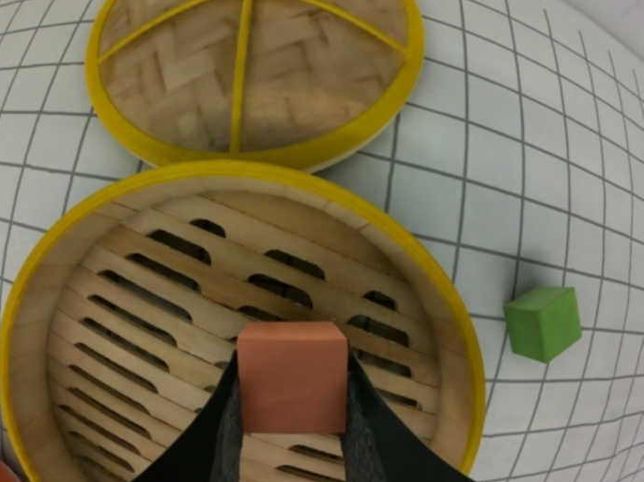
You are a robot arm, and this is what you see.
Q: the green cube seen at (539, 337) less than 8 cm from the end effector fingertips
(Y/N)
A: N.
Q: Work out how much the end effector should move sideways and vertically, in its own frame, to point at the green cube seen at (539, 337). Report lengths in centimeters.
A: right: 13.8, then down: 1.7
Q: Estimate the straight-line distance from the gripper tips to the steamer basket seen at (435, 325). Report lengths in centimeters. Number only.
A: 7.1
